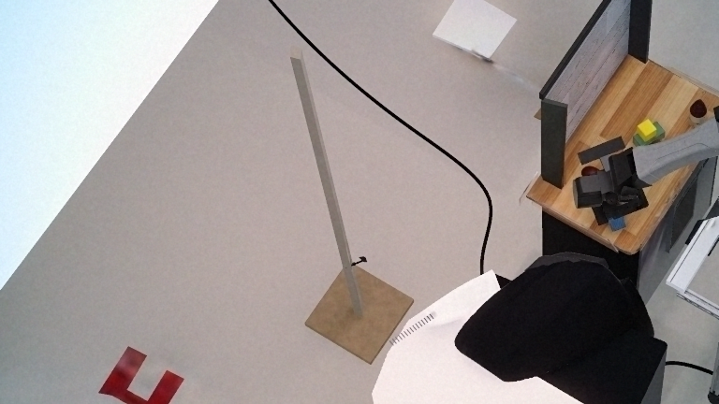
Depth reading at the point at (x=392, y=304)?
1) 4.1 feet
2) 16.9 feet
3) 8.3 feet

2

How far does the point at (x=704, y=300) sit from the point at (x=392, y=304)?
1) 1.6 feet
2) 4.9 feet
3) 8.6 feet
4) 2.8 feet

4

What's the distance from my viewpoint to the point at (x=339, y=299)?
1) 16.9 feet
2) 33.3 feet

1

What's the as-the-crow-flies distance from the point at (x=339, y=299) to the point at (x=523, y=275)?
1) 2.4 feet
2) 1.1 feet
3) 5.2 feet
4) 11.3 feet

1

Say the depth of the point at (x=523, y=275).
1) 54.6 feet
2) 28.5 feet
3) 14.8 feet

3

Compute the norm of the vector from the point at (x=626, y=175) to the point at (x=608, y=232).
1) 1.1 feet
2) 2.2 feet

1

How far back from the lens is the point at (x=608, y=232)?
1) 65.5 feet
2) 15.1 feet
3) 24.6 feet
4) 40.2 feet

2

